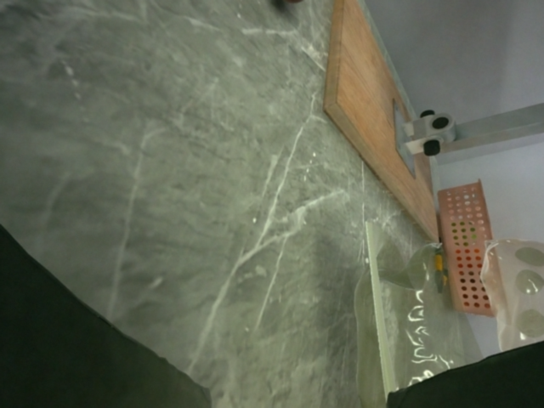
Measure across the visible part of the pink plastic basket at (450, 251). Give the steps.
Actual size ≈ 26.8 cm
Opposite edges: (461, 185), (479, 315)
Size in the image = √((479 − 461)² + (315 − 185)²) = 131 px
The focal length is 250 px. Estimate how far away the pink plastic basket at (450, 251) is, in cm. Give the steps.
Distance = focal length × actual size / size in the image = 250 × 26.8 / 131 = 51.1 cm
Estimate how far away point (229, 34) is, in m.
0.155
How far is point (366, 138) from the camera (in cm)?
27.1
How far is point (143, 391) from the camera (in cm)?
3.0
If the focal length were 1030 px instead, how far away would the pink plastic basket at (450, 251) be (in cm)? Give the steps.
Distance = focal length × actual size / size in the image = 1030 × 26.8 / 131 = 210.7 cm
